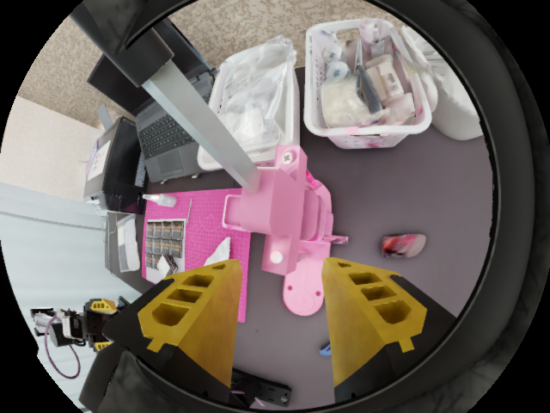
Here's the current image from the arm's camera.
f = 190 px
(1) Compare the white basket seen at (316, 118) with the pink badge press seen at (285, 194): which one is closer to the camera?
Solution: The pink badge press.
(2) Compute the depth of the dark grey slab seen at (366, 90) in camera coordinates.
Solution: Approximately 9.0 inches.
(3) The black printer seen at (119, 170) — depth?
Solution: Approximately 19.6 inches.
